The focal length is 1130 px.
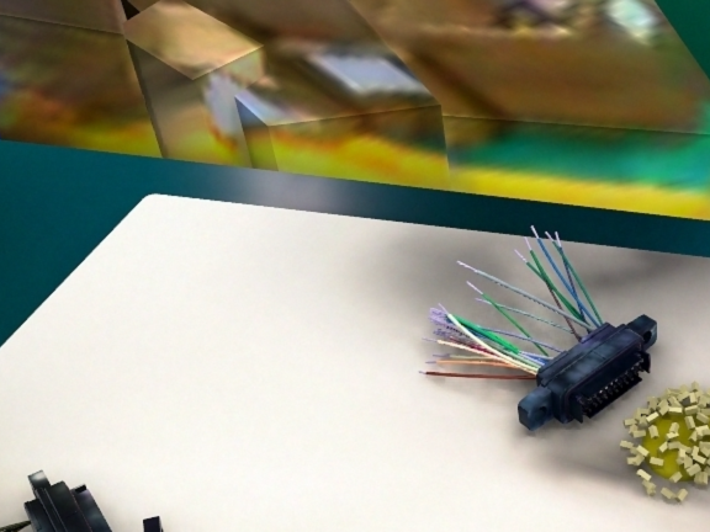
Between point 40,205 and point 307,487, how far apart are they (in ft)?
1.340

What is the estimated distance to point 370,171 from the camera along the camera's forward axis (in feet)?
6.373

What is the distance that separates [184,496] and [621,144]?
1.386 metres

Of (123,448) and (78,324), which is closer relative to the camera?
(123,448)

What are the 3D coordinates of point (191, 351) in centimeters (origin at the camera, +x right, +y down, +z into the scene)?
(-9.5, 5.0, 65.9)

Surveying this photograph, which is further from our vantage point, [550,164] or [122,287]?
[550,164]

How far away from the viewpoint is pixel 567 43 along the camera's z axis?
2.019m

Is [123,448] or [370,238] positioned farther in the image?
[370,238]

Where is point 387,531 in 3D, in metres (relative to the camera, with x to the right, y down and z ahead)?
(0.016, 0.127, 0.538)

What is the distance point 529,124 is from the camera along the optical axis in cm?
185.7

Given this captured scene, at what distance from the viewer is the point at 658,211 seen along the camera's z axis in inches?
73.98

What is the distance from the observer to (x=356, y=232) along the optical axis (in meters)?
0.723

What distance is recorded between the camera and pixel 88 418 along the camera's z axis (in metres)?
0.630

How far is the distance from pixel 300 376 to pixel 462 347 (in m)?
0.093

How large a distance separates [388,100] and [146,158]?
1027 millimetres

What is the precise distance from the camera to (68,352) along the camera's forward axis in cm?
67.5

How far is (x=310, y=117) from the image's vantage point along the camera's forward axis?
1889mm

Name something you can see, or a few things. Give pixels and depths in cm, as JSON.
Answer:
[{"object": "connector", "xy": [592, 366], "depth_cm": 56.6}]
